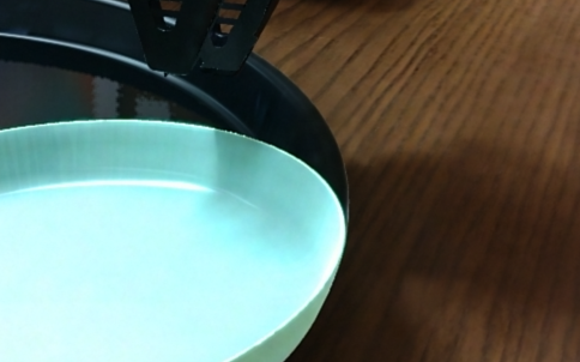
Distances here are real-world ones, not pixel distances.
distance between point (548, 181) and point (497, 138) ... 0.04 m
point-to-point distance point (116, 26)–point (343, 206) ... 0.19 m
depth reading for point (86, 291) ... 0.36 m
